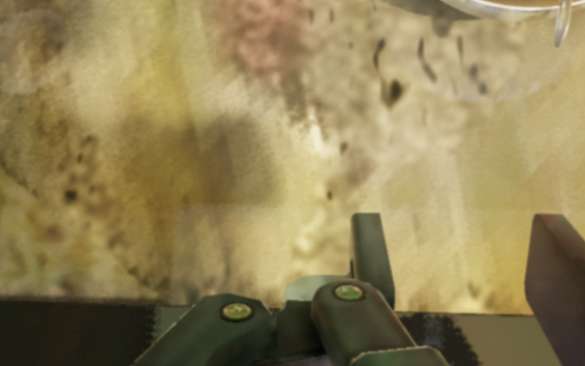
Q: Compute the depth of the point at [502, 172] in camera coordinates.
A: The camera is 323 millimetres from the point at [502, 172].
Q: I'd like to know the distance between the point at [50, 345] and the point at [479, 152].
A: Looks like 209 millimetres.
Q: Tell me if the point at [574, 99] is beyond 450 millimetres from the camera.
A: no
